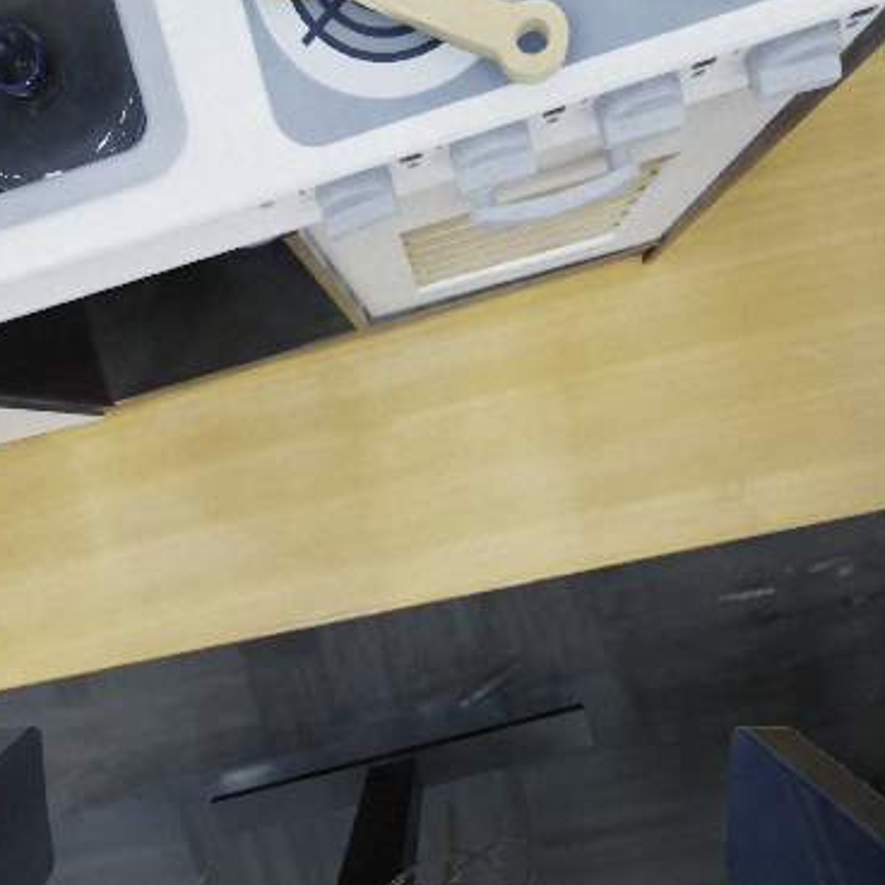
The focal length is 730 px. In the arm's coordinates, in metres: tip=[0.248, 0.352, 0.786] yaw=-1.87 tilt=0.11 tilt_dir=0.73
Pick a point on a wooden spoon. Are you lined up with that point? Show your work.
Wooden spoon: at (479, 34)
Where the gripper would land: (454, 485)
Gap right in the image: about 0.015 m
Gap up in the image: about 0.207 m
Image right, in the arm's axes = (cos(yaw), sin(yaw)) = (cos(-1.87), sin(-1.87)) = (-0.295, -0.956)
Image up, in the arm's axes = (-sin(yaw), cos(yaw)) = (0.956, -0.295)
Move = gap right * image right + gap up * image up = 0.015 * (-0.295, -0.956) + 0.207 * (0.956, -0.295) = (0.193, -0.075) m
New position = tip + move = (0.248, 0.352) + (0.193, -0.075) = (0.441, 0.277) m
Distance to move = sqrt(0.193^2 + (-0.075)^2) = 0.207 m
Lined up (within 0.02 m)? 0.207 >= 0.02, so no
